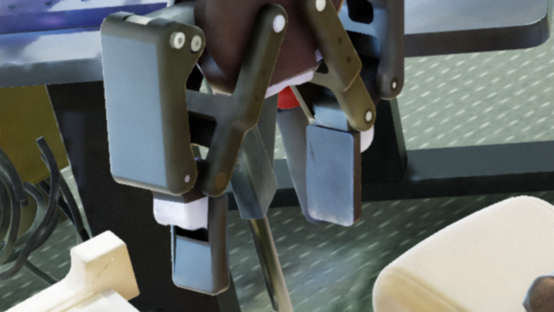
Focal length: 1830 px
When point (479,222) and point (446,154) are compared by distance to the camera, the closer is point (479,222).
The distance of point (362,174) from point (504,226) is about one hundred twenty-two centimetres.
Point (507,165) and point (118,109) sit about one hundred fifty-nine centimetres from each other.
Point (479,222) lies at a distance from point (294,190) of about one hundred twenty-four centimetres.
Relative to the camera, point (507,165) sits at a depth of two hundred fifteen centimetres.
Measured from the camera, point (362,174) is two hundred seventeen centimetres away.
